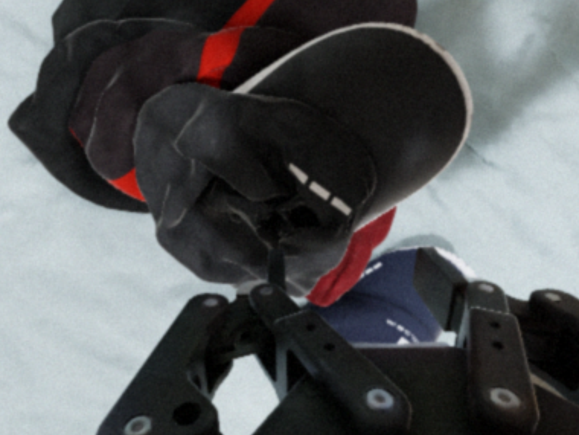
[INFO] the black cap at pixel (197, 147) depth estimate (inches): 8.4
[INFO] point (348, 318) depth (inches): 14.3
[INFO] farthest of point (486, 92) and point (191, 425): point (486, 92)
[INFO] farther object (point (6, 46) | point (576, 237)): point (576, 237)
[INFO] more distant of point (110, 28) / point (345, 127): point (110, 28)
